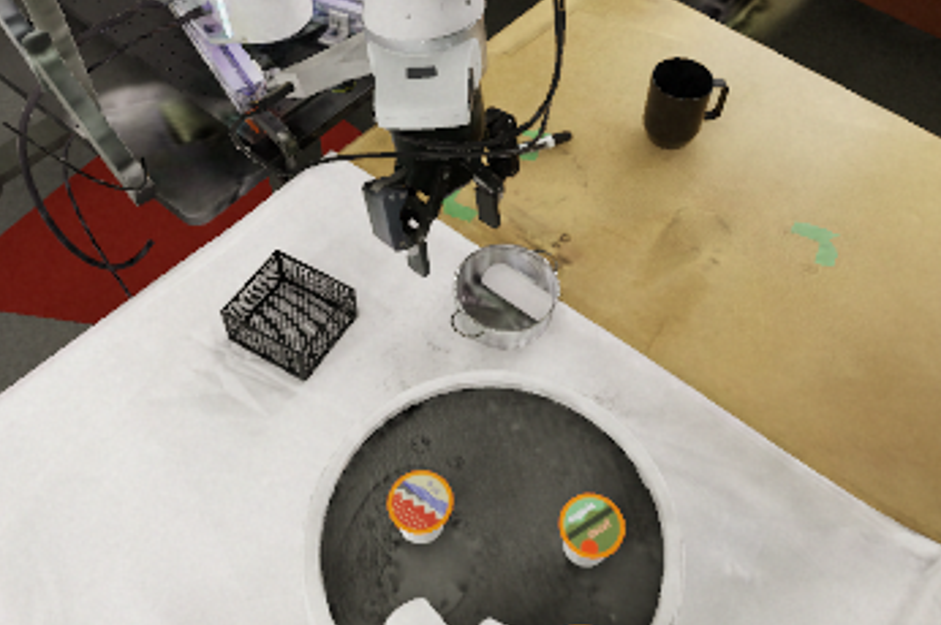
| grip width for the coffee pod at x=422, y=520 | 0.048m |
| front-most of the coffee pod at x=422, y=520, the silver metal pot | the coffee pod |
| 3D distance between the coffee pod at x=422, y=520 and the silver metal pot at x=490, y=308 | 0.401m |
